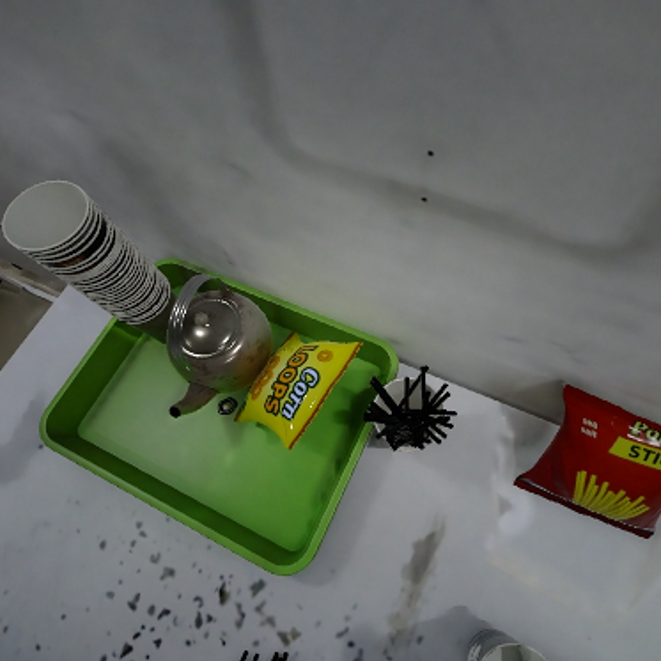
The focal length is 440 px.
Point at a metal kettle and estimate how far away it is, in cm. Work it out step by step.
Pixel: (254, 355)
Edges: (219, 278), (219, 392)
Span in the image = 392 - 278 = 114 px
Real span ≈ 13.1 cm
Depth = focal length · real span / span in the image = 440 · 13.1 / 114 = 50.6 cm
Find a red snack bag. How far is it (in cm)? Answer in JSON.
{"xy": [594, 458], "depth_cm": 41.6}
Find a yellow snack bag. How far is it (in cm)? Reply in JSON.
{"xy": [300, 401], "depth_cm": 45.7}
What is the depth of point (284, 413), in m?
0.457
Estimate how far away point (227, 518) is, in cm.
50.1
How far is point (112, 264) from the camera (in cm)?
42.1
